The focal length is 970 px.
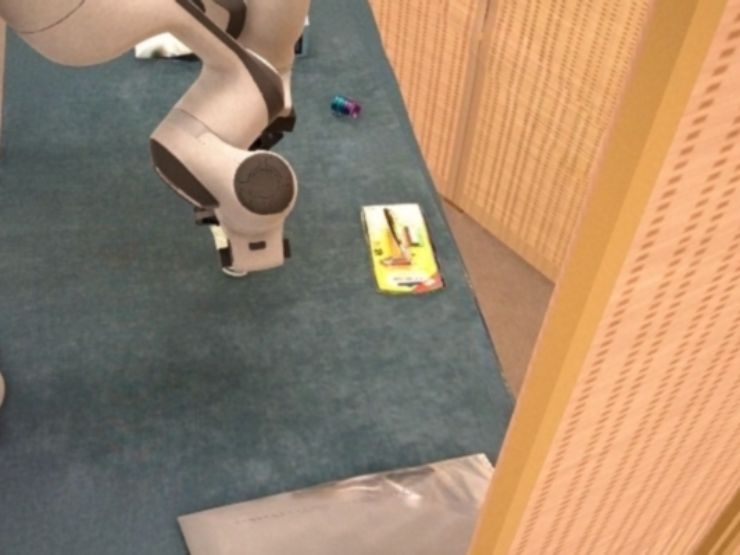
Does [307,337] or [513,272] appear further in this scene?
[513,272]

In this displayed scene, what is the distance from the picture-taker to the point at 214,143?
1.085m

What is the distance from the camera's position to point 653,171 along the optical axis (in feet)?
1.744

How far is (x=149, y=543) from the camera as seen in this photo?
117.7 centimetres

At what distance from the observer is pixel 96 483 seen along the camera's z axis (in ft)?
4.021

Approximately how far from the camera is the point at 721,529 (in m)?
1.301

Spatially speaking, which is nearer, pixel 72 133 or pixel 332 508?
pixel 332 508

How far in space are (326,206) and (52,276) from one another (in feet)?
1.457

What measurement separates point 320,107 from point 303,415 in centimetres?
67.0

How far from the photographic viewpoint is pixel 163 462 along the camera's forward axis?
125.3 centimetres

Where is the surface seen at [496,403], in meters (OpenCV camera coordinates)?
(0.177, 0.176, 1.356)

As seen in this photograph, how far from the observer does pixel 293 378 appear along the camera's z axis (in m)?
1.358

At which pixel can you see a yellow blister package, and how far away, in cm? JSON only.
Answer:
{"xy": [392, 247], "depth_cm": 153.5}

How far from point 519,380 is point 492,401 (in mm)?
978

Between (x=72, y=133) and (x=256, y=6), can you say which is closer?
(x=256, y=6)

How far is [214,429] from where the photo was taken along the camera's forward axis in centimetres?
129.2

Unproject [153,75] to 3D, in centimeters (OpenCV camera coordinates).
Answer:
(-39.9, -37.2, 179.2)

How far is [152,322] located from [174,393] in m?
0.131
